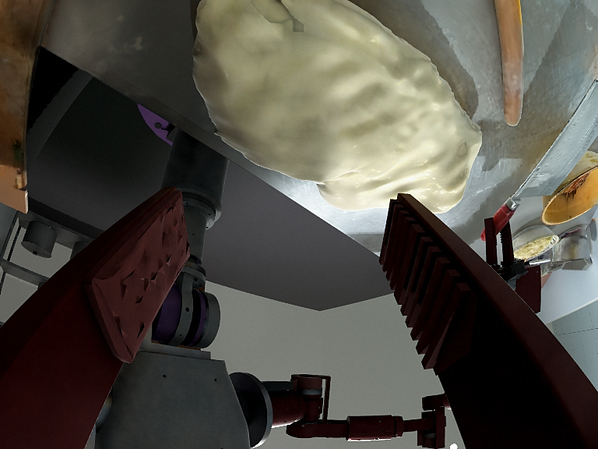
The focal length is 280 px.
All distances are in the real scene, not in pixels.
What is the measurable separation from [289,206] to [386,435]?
1550mm

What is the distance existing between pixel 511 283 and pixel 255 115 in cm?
43.0

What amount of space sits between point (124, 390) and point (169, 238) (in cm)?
40.4

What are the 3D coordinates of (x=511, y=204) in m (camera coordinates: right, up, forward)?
(0.307, 0.029, 0.327)

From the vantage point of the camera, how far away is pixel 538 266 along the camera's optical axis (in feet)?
1.143

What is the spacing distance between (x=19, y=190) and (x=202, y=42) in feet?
1.795

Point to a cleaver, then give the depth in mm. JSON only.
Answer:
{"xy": [570, 152], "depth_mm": 243}

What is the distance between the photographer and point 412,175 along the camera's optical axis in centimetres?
27.6

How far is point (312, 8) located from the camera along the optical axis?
16.6 cm

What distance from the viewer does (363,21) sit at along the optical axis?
16.9 cm

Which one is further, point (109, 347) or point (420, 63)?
point (420, 63)

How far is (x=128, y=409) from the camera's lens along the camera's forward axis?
0.288 m

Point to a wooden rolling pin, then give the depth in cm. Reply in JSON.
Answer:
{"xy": [513, 57], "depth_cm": 20.4}

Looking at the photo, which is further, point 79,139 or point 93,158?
point 93,158

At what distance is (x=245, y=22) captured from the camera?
15.1 centimetres

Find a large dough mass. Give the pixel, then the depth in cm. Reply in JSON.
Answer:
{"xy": [304, 84], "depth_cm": 19.3}

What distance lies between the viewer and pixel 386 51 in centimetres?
18.2

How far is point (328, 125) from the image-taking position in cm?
21.1

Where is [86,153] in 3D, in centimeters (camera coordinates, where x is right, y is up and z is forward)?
(-128.1, 42.5, 133.0)

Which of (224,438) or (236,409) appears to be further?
(236,409)
